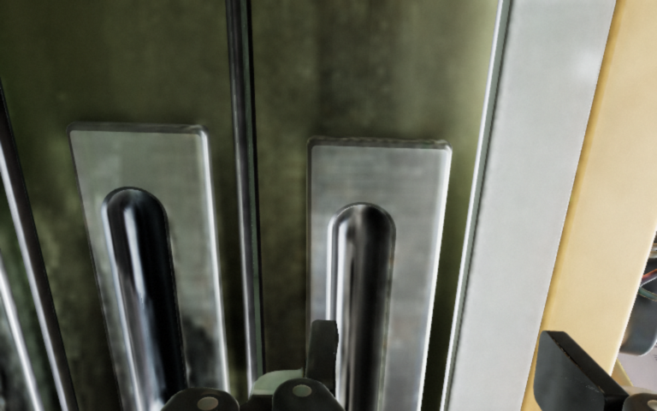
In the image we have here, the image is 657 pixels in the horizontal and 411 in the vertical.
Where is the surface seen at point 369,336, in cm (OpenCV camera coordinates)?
(1.9, 6.0, 25.0)

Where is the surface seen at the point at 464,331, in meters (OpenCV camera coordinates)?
(0.060, 0.056, 0.243)

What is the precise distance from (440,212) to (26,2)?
6.45 inches

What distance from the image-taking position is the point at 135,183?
20.8 cm

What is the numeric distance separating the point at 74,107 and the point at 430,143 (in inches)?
5.17

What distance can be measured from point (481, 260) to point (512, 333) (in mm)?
41

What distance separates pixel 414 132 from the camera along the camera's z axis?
198 millimetres

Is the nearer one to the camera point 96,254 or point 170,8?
point 170,8

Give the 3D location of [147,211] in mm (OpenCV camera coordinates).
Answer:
(-76, 2, 229)

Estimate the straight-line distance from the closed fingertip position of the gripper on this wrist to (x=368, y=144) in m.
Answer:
0.074

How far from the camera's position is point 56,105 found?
0.662 ft

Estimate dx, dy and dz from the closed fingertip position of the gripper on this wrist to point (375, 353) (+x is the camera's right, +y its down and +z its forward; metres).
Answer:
(-0.010, 0.025, 0.086)

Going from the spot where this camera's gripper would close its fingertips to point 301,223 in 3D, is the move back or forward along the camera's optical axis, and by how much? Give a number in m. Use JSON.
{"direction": "forward", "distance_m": 0.053}

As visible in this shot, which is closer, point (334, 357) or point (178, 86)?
point (334, 357)

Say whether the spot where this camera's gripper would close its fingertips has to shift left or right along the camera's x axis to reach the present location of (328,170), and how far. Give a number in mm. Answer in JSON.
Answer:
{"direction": "left", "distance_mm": 31}

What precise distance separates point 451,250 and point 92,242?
0.474 feet

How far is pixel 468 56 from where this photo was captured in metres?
0.186

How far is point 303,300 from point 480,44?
122 millimetres

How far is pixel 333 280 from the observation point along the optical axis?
8.99 inches

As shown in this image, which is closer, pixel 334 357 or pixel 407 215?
pixel 334 357

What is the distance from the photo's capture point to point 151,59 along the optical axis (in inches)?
7.59

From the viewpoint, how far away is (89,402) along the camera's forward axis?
0.871ft

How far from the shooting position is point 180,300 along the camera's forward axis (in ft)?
0.757

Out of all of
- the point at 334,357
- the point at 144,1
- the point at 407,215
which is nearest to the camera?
the point at 334,357

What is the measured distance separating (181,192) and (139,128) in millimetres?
28

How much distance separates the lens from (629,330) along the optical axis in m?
0.272

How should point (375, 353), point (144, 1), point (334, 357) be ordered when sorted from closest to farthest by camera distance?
point (334, 357) → point (144, 1) → point (375, 353)
